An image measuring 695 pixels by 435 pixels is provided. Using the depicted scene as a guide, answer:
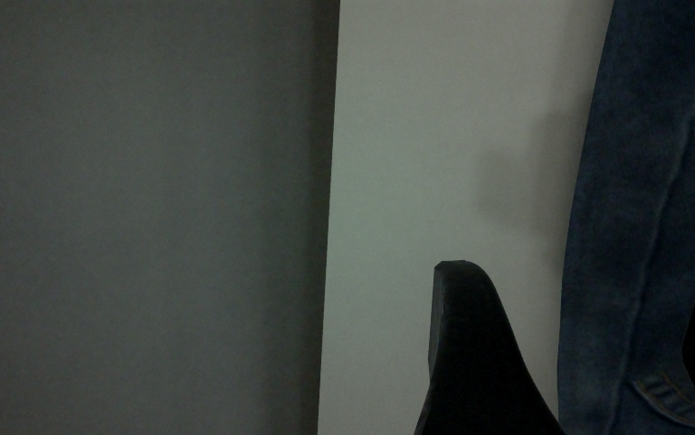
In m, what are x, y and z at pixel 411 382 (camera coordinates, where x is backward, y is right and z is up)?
(-0.255, 0.023, -0.059)

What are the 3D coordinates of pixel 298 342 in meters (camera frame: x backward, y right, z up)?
(-0.354, -0.024, -0.061)

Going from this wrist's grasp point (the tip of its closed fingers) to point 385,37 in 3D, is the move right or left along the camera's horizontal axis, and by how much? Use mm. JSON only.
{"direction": "left", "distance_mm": 27}

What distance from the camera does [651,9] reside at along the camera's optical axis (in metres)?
0.160

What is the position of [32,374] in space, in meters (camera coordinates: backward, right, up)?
(-0.214, -0.094, -0.047)

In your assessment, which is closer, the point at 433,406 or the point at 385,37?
the point at 433,406

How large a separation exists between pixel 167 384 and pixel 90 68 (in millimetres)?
123

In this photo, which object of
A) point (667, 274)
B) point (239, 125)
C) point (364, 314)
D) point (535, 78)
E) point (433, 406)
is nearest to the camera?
point (433, 406)

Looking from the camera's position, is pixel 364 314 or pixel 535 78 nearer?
pixel 535 78

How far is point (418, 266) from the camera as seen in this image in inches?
9.37

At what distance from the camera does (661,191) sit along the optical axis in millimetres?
173

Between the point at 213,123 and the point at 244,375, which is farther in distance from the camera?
the point at 244,375

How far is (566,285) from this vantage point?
19.2cm

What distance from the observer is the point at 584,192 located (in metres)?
0.182

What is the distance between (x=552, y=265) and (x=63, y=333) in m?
0.150

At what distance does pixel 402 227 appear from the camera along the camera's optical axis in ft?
0.775

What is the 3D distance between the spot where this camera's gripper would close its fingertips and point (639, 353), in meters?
0.084

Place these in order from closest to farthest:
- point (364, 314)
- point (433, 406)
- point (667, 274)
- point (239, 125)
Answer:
point (433, 406) → point (667, 274) → point (364, 314) → point (239, 125)

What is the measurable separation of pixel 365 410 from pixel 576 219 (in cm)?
12.3

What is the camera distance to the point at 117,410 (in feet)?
0.819

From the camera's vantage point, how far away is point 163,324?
26.2cm

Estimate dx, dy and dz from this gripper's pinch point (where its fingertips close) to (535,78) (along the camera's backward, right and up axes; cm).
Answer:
(-8.2, 1.4, 5.2)

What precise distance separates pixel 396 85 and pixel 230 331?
0.135 metres

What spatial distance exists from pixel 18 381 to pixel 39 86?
0.085 meters

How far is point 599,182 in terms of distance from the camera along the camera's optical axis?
0.179m

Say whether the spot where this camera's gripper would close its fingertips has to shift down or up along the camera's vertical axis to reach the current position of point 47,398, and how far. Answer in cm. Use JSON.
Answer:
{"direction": "down", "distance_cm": 4.1}

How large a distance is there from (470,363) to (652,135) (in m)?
0.114
